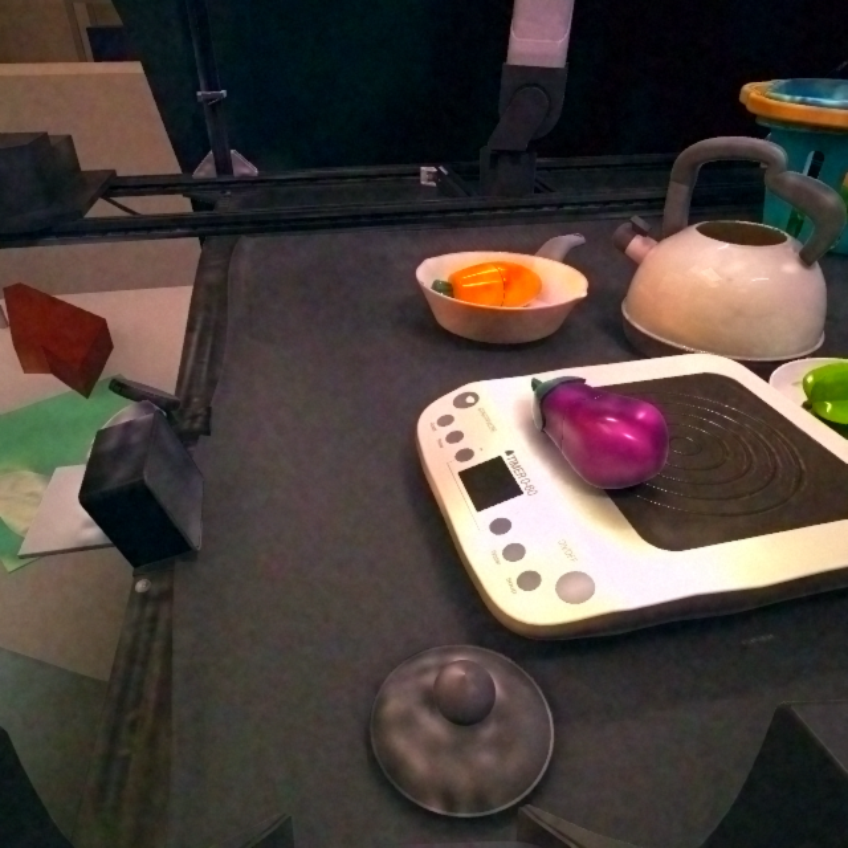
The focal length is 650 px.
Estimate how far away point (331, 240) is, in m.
0.633
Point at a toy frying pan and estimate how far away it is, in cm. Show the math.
Pixel: (449, 312)
Endpoints: (430, 307), (587, 281)
Apparent span = √((587 − 430)² + (307 − 281)²) = 159 px
Physical span ≈ 11.1 cm
Depth = focal length × physical span / apparent span = 650 × 11.1 / 159 = 45.4 cm
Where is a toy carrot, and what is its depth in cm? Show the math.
Pixel: (514, 277)
Endpoints: (511, 262), (524, 304)
Apparent span = √((524 − 511)² + (304 − 262)²) = 44 px
Physical span ≈ 3.1 cm
Depth = focal length × physical span / apparent span = 650 × 3.1 / 44 = 45.8 cm
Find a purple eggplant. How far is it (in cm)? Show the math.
Pixel: (574, 419)
Endpoints: (578, 474), (609, 392)
Apparent span = √((609 − 578)² + (474 − 392)²) = 88 px
Physical span ≈ 3.8 cm
Depth = focal length × physical span / apparent span = 650 × 3.8 / 88 = 28.1 cm
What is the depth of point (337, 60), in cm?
75.4
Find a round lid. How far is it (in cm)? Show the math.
Pixel: (490, 757)
Endpoints: (370, 730), (555, 730)
Apparent span = 555 − 370 = 185 px
Physical span ≈ 5.9 cm
Depth = focal length × physical span / apparent span = 650 × 5.9 / 185 = 20.7 cm
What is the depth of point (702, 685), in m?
0.226
